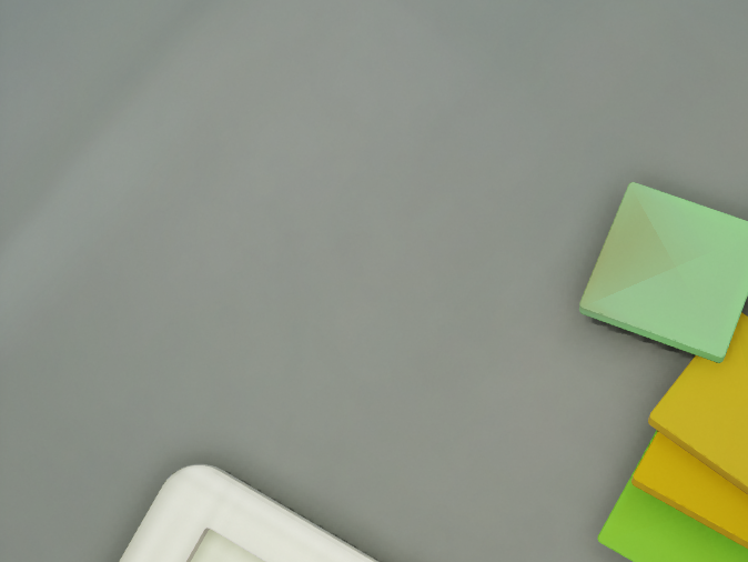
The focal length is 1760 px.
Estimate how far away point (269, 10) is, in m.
0.34
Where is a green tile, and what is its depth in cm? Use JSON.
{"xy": [671, 262], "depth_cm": 31.0}
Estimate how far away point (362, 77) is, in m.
0.33
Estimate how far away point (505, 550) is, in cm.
31.2
